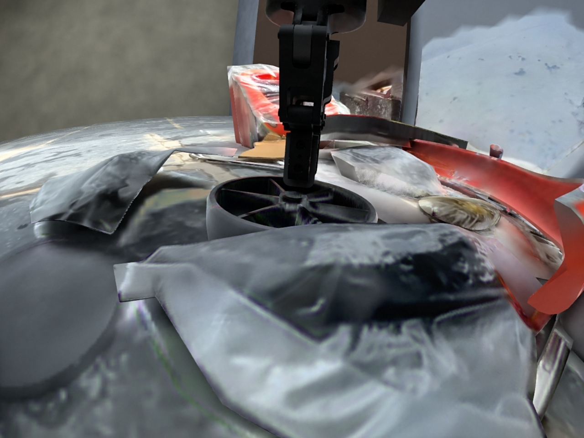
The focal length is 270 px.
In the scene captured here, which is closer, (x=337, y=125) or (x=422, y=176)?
(x=422, y=176)

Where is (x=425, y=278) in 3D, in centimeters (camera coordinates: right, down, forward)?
(5.6, 2.5, 10.1)

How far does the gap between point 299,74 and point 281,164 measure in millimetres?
286

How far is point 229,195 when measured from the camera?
172 millimetres

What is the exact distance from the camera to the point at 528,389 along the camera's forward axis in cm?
6.0

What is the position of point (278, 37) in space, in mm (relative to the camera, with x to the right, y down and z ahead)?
(-7, -96, 119)

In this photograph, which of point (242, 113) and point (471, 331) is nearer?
point (471, 331)

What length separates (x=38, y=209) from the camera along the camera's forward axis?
0.468 ft

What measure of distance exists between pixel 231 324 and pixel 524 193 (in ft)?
1.19

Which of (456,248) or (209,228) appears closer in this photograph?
(456,248)

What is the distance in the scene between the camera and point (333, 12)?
0.14 meters

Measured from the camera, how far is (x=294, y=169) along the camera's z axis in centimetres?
18.0

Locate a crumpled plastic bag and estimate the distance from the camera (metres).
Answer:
(397,170), 0.313 metres

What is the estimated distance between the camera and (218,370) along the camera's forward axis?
0.07m

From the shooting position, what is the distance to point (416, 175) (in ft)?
1.03

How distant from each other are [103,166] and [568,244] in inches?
10.84

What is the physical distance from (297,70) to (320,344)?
12.8cm

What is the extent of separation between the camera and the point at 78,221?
0.421 ft
